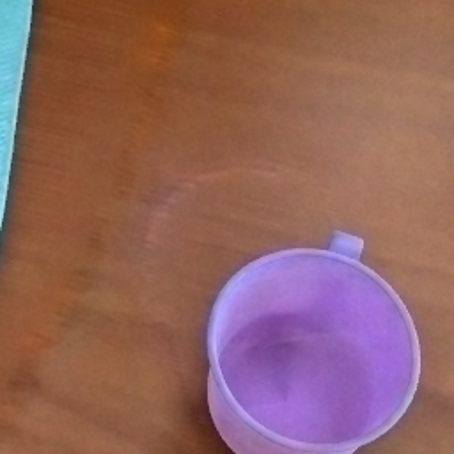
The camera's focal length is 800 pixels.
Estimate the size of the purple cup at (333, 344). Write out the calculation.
Real size ≈ 5.7 cm
Edges: (209, 406), (406, 308)
Apparent size = √((406 − 209)² + (406 − 308)²) = 220 px
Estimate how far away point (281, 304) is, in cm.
22.4
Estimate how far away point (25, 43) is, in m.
0.280
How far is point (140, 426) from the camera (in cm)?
23.0
